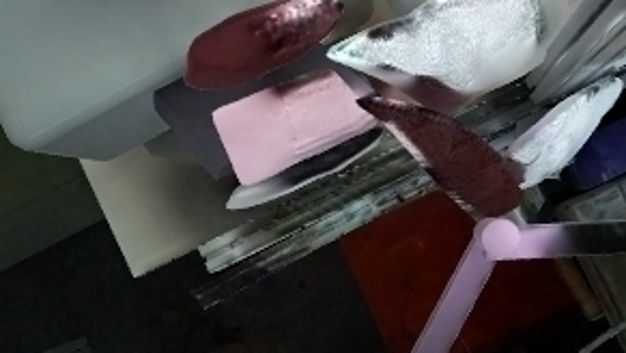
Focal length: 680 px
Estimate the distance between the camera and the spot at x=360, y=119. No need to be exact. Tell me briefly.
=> Somewhere near 74 cm.
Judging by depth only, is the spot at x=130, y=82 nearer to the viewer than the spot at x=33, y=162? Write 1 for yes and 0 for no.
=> 1
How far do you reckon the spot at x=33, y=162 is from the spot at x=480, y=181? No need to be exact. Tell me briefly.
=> Roughly 82 cm.
